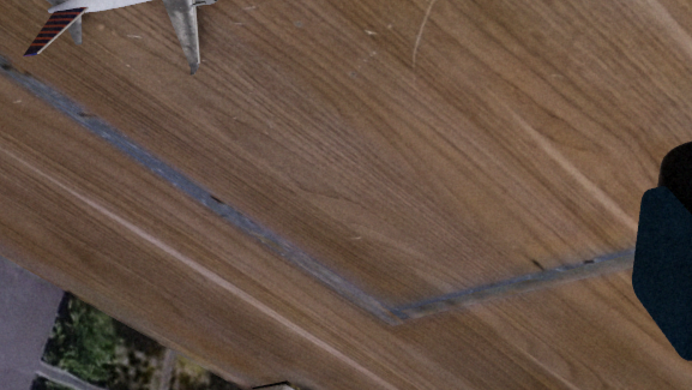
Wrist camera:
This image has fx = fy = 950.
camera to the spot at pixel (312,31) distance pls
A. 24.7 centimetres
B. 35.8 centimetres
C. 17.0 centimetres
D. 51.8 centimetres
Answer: D
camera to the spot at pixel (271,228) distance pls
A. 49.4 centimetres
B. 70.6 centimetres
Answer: B
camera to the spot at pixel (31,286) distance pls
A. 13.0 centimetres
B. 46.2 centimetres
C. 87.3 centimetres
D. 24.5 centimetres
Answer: C
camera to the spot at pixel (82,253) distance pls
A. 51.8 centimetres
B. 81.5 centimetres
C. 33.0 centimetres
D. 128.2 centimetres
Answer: B
